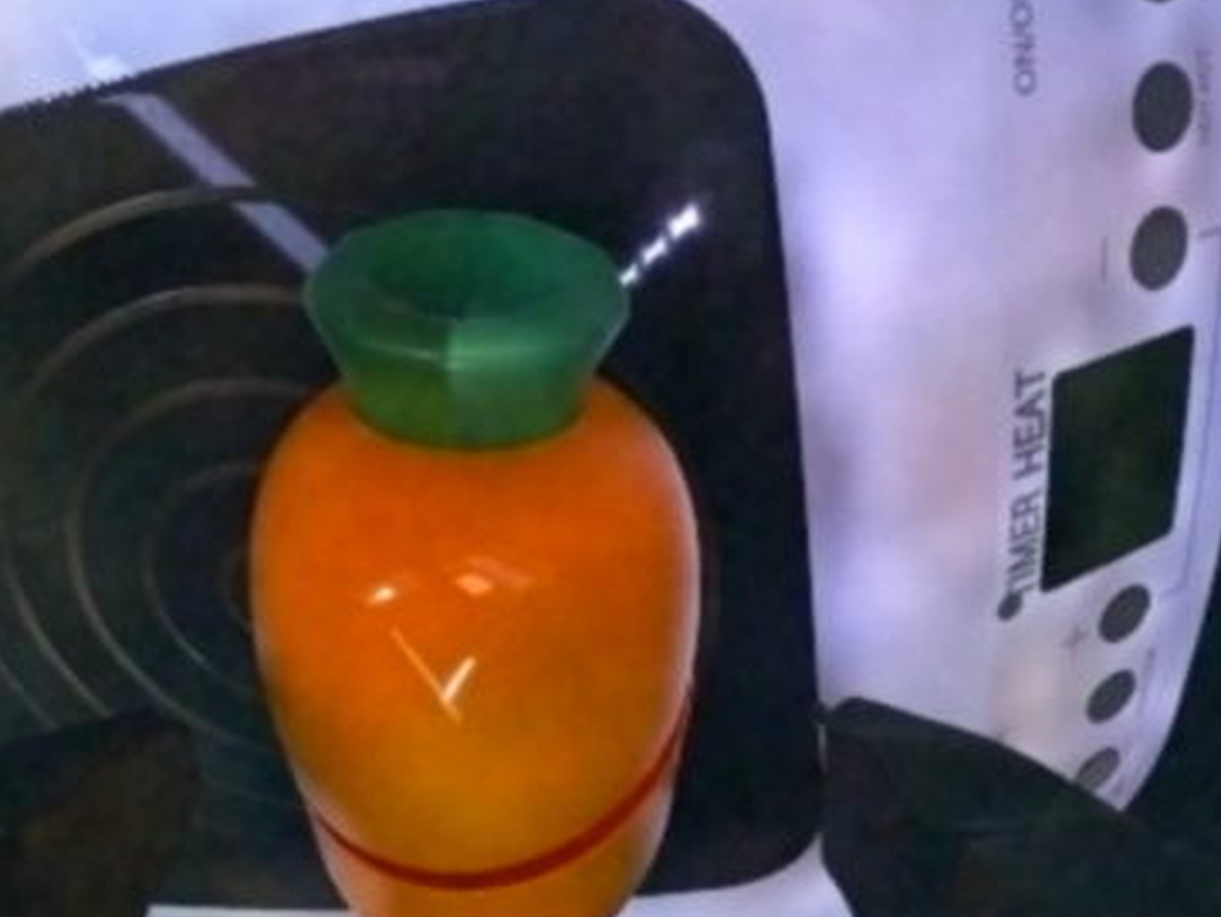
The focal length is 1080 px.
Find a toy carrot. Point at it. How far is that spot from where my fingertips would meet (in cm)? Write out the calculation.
Where the fingertips would meet: at (493, 723), depth ≈ 9.1 cm
Toy carrot: at (438, 715), depth ≈ 6.8 cm
Forward = object depth - fingertip depth = 6.8 - 9.1 = -2.3 cm
Right of the fingertips ≈ -0.1 cm
Down from the fingertips ≈ -0.9 cm
Total distance = √(forward² + right² + down²) = √((-2.3)² + (-0.1)² + (-0.9)²) = 2.5 cm
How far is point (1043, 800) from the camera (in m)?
0.063
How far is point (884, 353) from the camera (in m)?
0.097
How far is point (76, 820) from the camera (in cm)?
6.8
